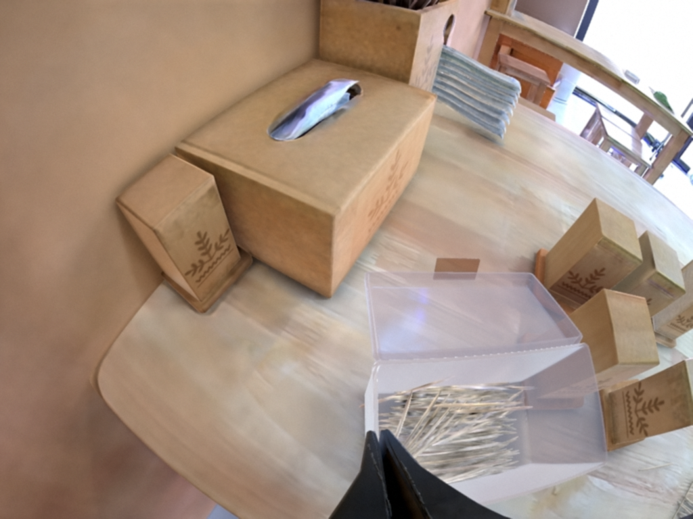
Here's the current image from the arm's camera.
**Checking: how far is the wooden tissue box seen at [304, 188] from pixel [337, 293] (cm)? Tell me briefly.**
8.9cm

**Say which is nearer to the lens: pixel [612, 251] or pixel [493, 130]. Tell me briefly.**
Pretty sure it's pixel [612, 251].

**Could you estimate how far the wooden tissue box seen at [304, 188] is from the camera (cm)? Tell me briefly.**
14.9cm, roughly.

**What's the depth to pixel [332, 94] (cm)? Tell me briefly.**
19.0cm or so.

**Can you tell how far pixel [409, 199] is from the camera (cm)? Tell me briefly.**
27.0cm or so.

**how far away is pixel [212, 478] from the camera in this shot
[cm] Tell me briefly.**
Depth: 14.1cm.

